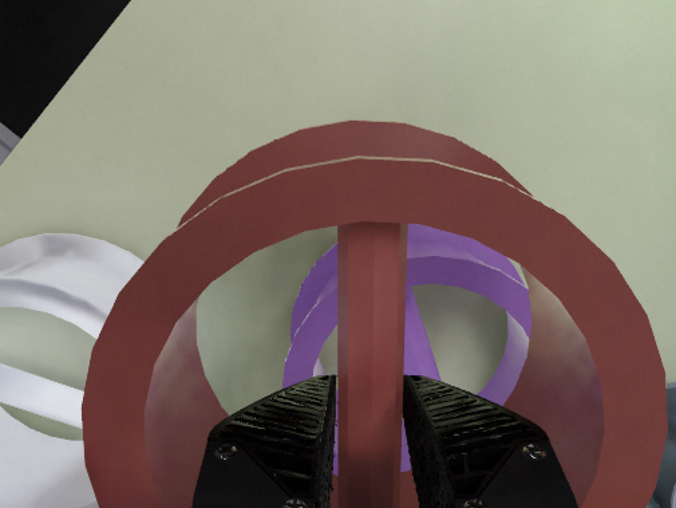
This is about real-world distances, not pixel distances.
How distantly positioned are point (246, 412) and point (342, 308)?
37 millimetres

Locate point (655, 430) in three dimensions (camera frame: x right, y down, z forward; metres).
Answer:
(0.079, 0.044, 0.175)

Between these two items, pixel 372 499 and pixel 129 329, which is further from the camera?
pixel 372 499

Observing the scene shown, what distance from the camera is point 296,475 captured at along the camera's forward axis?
5.64 inches

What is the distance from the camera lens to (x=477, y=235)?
16.1 cm

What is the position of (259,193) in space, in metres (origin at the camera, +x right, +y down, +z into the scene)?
(-0.018, -0.013, 0.156)

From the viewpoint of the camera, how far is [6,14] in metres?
0.761

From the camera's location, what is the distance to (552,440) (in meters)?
0.210

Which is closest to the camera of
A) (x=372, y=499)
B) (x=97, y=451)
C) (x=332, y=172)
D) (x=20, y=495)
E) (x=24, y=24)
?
(x=332, y=172)

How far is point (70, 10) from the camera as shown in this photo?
760 mm

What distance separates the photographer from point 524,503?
13.5cm

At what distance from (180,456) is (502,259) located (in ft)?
0.679

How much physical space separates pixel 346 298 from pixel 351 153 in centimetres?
5.7

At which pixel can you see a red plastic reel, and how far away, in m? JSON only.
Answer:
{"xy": [615, 373], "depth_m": 0.171}

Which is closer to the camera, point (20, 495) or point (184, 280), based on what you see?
point (184, 280)

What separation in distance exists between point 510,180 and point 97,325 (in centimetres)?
18.2

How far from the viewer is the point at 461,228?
16.0 cm

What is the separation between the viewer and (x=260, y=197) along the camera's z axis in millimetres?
157
